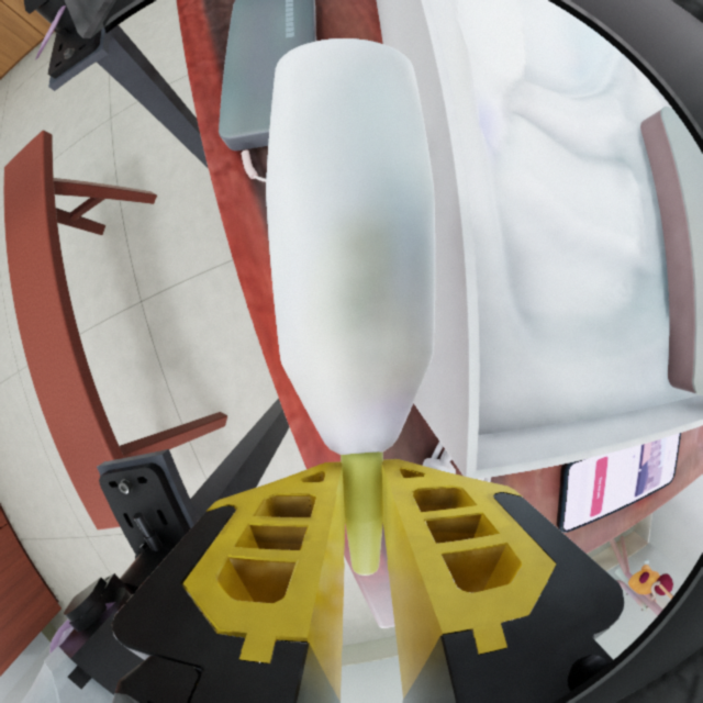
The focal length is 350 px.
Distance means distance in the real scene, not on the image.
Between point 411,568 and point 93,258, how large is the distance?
1.38 metres

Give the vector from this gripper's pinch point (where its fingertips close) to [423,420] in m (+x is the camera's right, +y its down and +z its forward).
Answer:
(0.048, 0.014, 0.145)

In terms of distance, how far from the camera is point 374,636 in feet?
3.75

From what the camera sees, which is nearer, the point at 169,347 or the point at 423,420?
the point at 423,420

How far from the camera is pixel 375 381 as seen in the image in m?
0.08

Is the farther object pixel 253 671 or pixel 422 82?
pixel 422 82

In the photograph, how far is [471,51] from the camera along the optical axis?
144mm

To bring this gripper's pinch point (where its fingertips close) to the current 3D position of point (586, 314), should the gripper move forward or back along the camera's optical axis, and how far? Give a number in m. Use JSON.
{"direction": "forward", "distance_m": 0.070}

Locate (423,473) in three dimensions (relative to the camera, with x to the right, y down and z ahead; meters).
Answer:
(0.017, 0.029, 0.077)

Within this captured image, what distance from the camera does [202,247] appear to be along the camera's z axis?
3.236 feet

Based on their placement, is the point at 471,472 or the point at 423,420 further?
the point at 423,420

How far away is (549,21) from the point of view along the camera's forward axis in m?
0.15

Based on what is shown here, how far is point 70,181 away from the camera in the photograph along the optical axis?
0.60 m

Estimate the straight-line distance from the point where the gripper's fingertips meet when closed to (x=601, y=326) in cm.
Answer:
15.8

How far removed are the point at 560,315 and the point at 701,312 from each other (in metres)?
0.09

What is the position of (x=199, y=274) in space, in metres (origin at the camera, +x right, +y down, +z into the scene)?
(-0.471, -0.240, 0.995)

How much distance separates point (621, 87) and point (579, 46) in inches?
2.39

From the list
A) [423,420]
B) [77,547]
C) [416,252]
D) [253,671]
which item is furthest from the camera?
[77,547]

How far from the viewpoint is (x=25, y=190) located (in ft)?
1.61

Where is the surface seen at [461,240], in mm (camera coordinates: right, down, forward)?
(36, -37, 107)

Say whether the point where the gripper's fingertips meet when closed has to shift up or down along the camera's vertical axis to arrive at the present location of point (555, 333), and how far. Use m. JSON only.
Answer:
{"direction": "up", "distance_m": 0.044}

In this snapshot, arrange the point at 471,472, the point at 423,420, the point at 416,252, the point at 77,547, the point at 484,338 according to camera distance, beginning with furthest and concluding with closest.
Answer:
the point at 77,547
the point at 423,420
the point at 484,338
the point at 471,472
the point at 416,252

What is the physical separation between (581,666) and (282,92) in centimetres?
12.4

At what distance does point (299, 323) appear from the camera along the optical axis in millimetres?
76

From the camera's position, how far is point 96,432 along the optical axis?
1.782 feet

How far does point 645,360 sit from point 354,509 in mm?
175

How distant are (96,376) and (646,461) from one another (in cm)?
144.2
